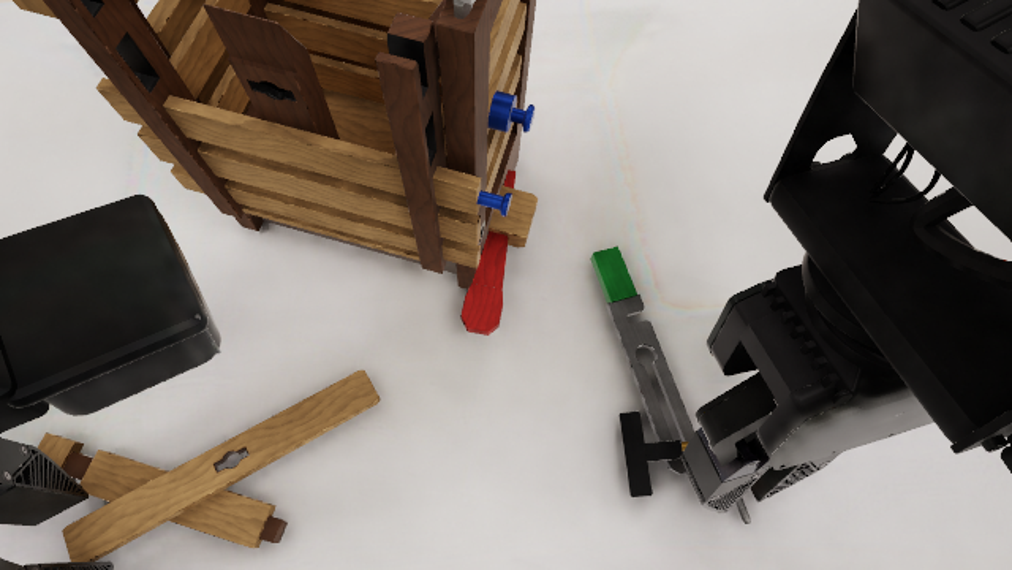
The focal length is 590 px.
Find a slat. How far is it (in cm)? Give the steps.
Pixel: (237, 518)
Opposite edges: (197, 505), (283, 533)
Size in pixels = √((283 - 197)² + (533 - 505)²) = 90 px
Actual size ≈ 4.8 cm
Distance = focal length · actual size / size in pixels = 590 · 4.8 / 90 = 31.5 cm
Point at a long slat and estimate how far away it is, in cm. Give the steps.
Pixel: (177, 491)
Opposite edges: (209, 449), (229, 486)
Size in pixels = √((229 - 209)² + (486 - 449)²) = 42 px
Actual size ≈ 2.3 cm
Distance = focal length · actual size / size in pixels = 590 · 2.3 / 42 = 32.3 cm
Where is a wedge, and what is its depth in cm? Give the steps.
Pixel: (483, 293)
Opposite edges: (477, 333), (497, 232)
Size in pixels = √((497 - 477)² + (333 - 232)²) = 103 px
Actual size ≈ 6.2 cm
Distance = focal length · actual size / size in pixels = 590 · 6.2 / 103 = 35.5 cm
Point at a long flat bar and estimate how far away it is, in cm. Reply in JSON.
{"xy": [617, 269], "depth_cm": 37.2}
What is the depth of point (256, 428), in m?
0.325
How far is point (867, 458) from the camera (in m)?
0.346
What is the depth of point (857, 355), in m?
0.178
